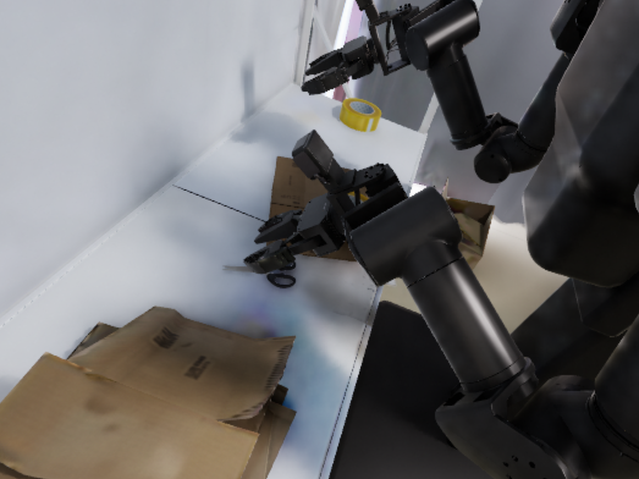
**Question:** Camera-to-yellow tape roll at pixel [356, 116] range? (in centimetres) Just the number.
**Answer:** 112.9

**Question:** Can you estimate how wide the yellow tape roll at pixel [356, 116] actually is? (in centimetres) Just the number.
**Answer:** 12.2

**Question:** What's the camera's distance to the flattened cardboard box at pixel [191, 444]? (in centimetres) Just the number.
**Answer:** 38.0

